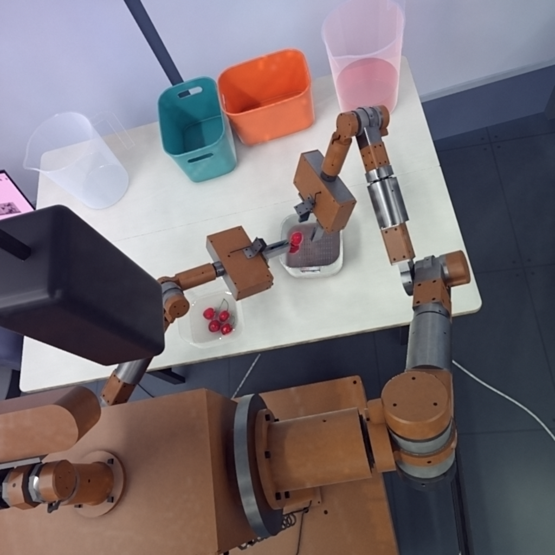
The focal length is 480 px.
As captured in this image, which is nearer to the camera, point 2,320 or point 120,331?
point 2,320

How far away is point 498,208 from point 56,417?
6.463ft

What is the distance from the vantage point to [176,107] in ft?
4.653

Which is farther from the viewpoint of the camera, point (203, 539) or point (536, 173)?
point (536, 173)

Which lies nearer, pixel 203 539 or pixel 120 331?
pixel 120 331

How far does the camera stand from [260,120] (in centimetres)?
130.3

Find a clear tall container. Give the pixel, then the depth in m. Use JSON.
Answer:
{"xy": [82, 165], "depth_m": 1.260}

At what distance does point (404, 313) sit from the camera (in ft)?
3.681

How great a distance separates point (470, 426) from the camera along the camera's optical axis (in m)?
1.707

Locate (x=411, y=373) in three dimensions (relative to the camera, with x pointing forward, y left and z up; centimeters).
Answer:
(56.4, -15.7, -11.3)

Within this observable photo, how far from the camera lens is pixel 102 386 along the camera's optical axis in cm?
208.4

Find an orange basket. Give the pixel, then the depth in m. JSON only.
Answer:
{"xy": [285, 97], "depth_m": 1.444}

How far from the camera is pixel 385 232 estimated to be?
2.933 ft

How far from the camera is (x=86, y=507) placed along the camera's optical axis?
52.8 cm

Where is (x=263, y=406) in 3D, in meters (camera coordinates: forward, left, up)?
(0.649, 0.019, -0.174)

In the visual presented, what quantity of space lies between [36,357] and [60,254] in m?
1.113

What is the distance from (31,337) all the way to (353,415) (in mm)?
364

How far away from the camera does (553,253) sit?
186.9 centimetres

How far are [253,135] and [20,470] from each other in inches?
43.55

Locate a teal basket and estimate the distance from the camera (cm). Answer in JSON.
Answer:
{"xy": [199, 152], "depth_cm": 126.4}
